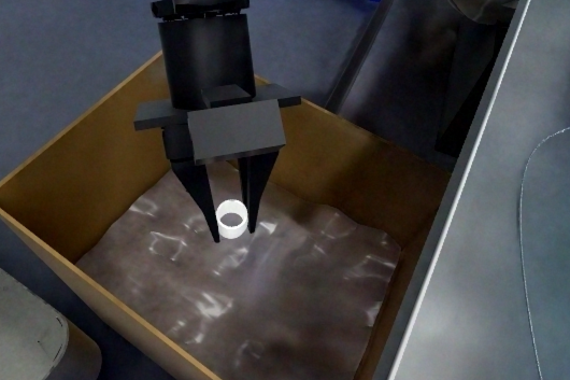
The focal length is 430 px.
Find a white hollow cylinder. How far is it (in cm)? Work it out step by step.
Position in the image: (223, 210)
Opposite edges: (230, 200), (234, 237)
Apparent size = sqrt((234 - 230)**2 + (237 - 200)**2) = 37 px
Physical size ~ 2.7 cm
Distance from the camera = focal length * physical size / apparent size = 430 * 2.7 / 37 = 31.4 cm
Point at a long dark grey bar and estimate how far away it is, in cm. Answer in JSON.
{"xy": [358, 55], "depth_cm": 129.1}
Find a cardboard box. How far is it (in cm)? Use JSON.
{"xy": [97, 170], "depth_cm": 57.1}
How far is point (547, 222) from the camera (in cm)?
19.3
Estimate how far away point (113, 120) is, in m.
0.549
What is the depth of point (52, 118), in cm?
110.5
